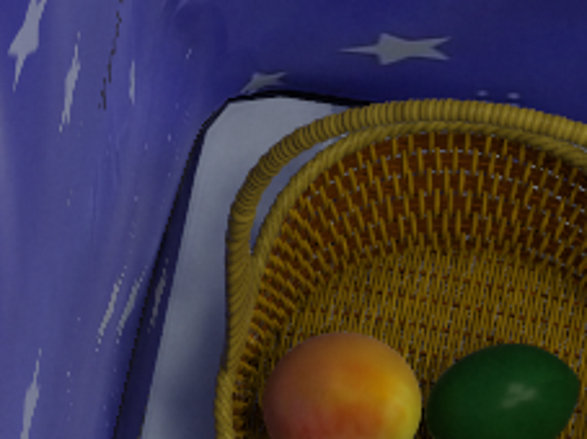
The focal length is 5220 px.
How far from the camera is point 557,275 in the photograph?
258.1cm

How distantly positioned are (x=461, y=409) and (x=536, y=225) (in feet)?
0.43

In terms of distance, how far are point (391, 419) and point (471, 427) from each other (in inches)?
1.57

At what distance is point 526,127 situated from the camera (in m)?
2.31

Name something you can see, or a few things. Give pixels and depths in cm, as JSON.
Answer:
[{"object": "peach", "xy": [363, 401], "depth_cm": 246.5}, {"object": "green fruit", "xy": [521, 391], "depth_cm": 248.0}]

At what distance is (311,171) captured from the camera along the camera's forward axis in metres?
2.52

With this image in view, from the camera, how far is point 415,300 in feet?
8.42

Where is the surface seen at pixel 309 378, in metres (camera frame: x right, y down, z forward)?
(0.007, 0.075, 2.470)

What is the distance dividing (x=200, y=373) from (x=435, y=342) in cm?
11.7

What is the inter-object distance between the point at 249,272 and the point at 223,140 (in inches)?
7.66

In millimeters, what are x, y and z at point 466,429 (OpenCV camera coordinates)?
(82, 100, 2483)

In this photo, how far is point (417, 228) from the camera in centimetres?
258.2

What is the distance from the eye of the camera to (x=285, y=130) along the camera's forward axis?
262.6cm

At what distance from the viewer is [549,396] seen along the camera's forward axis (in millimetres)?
2485

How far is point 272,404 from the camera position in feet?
8.14
